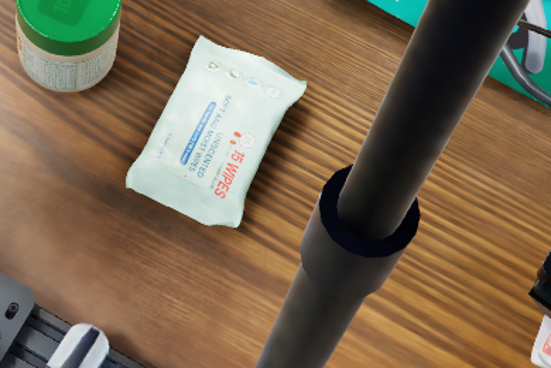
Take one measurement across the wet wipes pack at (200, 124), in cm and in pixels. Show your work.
Physical size: about 7.0 cm
Edge pixels: (165, 107), (262, 155)
Apparent size = sqrt((262 - 165)^2 + (155 - 107)^2) = 108 px
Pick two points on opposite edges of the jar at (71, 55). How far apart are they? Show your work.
Physical size: about 6.3 cm
Edge pixels: (18, 52), (114, 59)
Apparent size = sqrt((114 - 18)^2 + (59 - 52)^2) = 96 px
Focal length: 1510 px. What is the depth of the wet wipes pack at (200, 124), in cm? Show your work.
Depth = focal length * physical size / apparent size = 1510 * 7.0 / 108 = 97.9 cm
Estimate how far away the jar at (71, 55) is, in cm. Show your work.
Depth = focal length * physical size / apparent size = 1510 * 6.3 / 96 = 99.1 cm
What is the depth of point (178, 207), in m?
0.959
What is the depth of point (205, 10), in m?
1.033
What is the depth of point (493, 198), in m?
0.982
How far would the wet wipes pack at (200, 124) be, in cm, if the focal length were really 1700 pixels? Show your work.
Depth = focal length * physical size / apparent size = 1700 * 7.0 / 108 = 110.2 cm
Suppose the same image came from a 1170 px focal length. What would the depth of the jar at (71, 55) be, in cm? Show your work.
Depth = focal length * physical size / apparent size = 1170 * 6.3 / 96 = 76.8 cm
